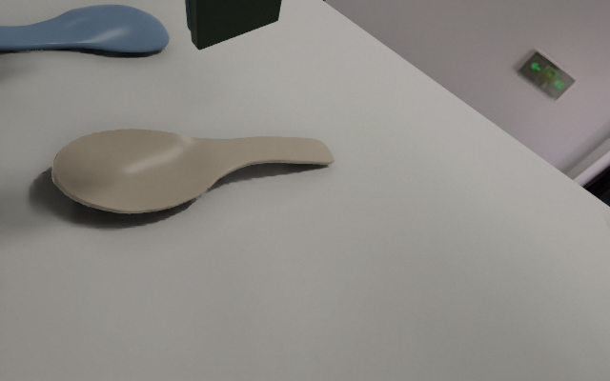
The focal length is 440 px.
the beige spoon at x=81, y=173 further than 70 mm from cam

yes

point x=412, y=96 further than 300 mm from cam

yes

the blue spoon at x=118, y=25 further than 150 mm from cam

yes

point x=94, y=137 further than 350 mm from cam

no

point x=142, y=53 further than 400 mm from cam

no

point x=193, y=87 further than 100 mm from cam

yes

